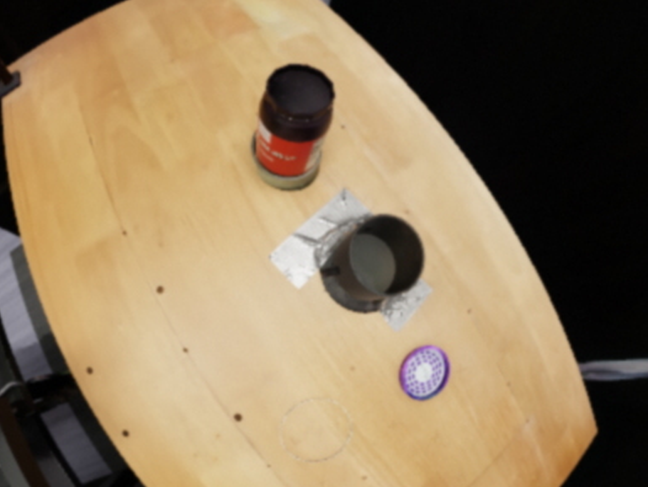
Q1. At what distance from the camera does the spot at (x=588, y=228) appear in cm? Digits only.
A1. 52.7

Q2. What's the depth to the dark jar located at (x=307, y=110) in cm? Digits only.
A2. 25.0

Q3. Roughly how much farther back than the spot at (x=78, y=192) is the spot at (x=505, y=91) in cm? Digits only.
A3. 20.7

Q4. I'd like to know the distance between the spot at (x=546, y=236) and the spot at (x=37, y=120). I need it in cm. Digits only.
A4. 103.5

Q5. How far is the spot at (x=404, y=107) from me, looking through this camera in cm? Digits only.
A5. 43.1

